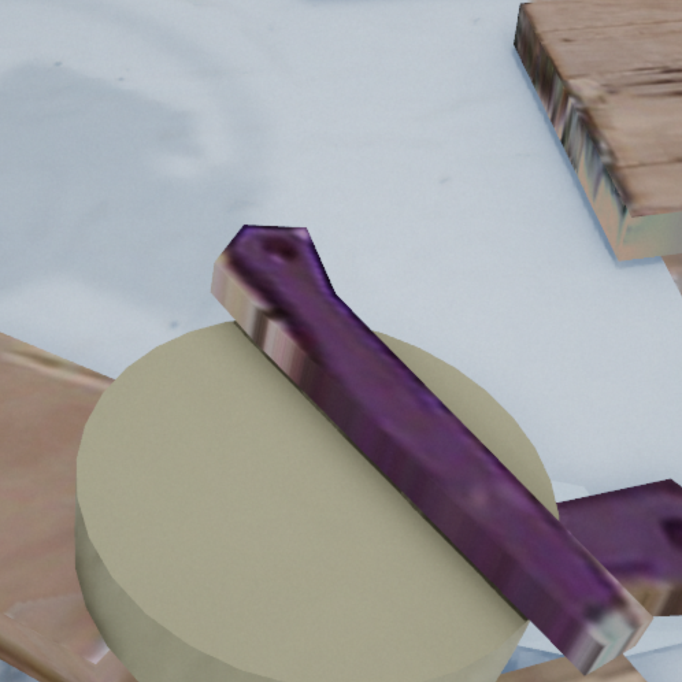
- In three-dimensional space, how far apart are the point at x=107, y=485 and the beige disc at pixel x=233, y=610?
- 1.4 inches
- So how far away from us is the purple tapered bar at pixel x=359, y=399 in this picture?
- 8.3 inches
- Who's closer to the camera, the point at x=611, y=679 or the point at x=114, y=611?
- the point at x=114, y=611
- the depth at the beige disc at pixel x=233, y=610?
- 7.0 inches
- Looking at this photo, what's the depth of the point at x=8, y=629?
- 7.9 inches
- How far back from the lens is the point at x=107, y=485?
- 7.6 inches
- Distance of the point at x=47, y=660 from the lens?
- 7.9 inches
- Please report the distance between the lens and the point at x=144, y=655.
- 7.2 inches
